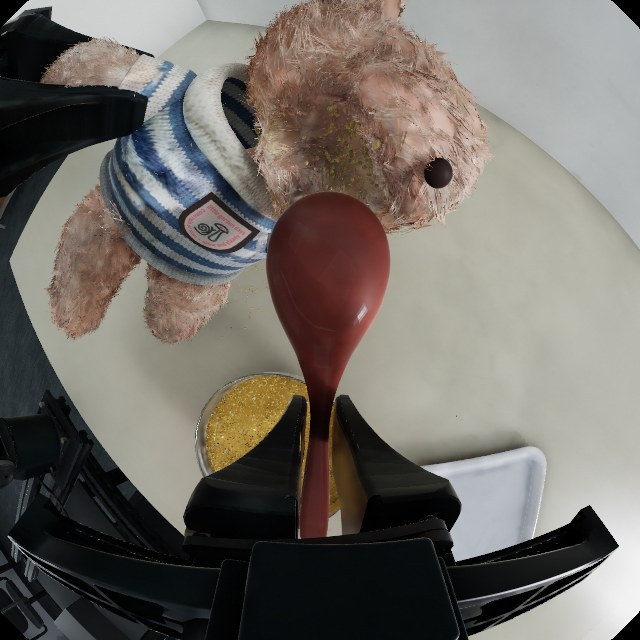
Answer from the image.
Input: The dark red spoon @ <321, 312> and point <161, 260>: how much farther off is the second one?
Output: 5.8 cm
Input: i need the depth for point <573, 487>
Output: 23.3 cm
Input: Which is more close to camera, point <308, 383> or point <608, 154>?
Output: point <308, 383>
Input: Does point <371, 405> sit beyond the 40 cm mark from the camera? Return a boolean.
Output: false
